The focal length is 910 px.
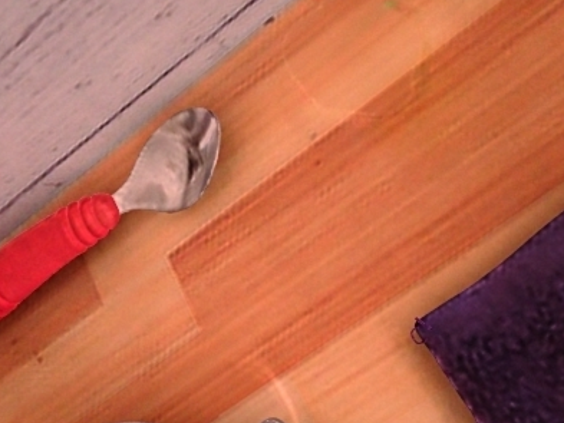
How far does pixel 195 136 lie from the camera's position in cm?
31.0

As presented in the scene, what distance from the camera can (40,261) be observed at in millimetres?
319

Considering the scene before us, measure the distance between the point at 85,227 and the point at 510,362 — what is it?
0.156 m

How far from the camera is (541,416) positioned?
22.6 centimetres

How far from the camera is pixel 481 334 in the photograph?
0.239 m

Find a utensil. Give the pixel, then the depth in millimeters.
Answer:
(185, 151), 313 millimeters

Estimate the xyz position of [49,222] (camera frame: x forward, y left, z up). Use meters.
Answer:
(0.322, 0.082, -0.004)

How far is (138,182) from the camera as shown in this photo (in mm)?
319

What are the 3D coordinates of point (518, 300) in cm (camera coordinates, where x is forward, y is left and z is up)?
(23.7, -6.2, -2.3)

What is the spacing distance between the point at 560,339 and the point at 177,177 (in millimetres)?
144

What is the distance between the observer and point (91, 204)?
319 mm

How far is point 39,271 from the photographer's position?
320 millimetres

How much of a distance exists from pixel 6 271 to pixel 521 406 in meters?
0.187

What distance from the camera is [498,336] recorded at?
0.237m
